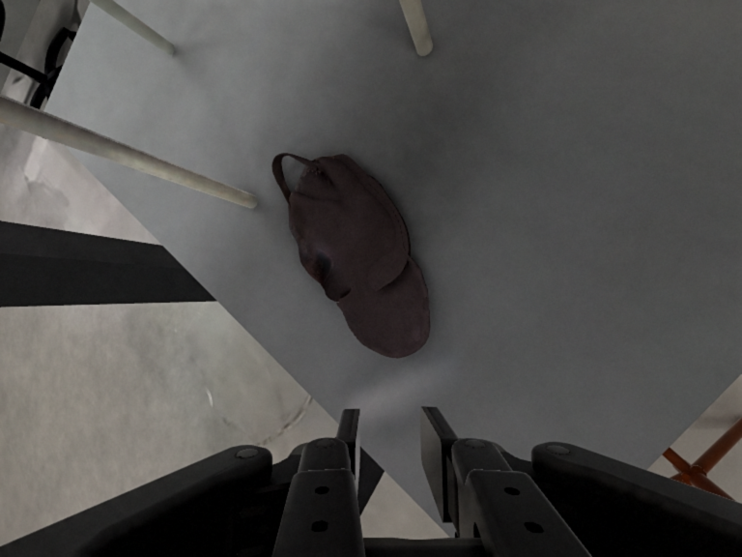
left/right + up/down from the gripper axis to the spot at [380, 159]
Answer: 0.005 meters to the right; 0.258 meters up
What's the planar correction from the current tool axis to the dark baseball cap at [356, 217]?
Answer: 0.026 meters to the left; 0.176 meters up
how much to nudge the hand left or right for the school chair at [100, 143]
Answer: 0.263 meters to the left
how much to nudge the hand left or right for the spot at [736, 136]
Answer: 0.335 meters to the right
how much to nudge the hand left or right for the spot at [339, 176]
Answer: 0.049 meters to the left
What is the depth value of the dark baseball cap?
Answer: 0.389 meters
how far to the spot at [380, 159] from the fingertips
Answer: 0.361 meters
